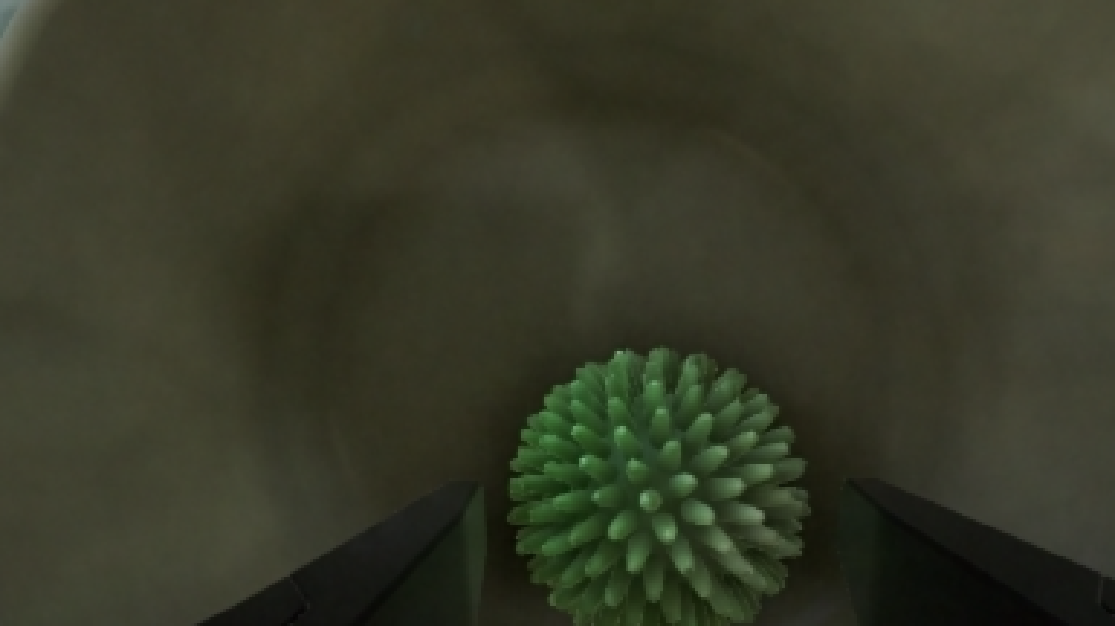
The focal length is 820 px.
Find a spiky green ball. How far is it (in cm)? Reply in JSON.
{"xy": [676, 554], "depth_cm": 10.5}
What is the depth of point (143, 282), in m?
0.11
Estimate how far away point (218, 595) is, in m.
0.11
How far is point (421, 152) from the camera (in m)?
0.14
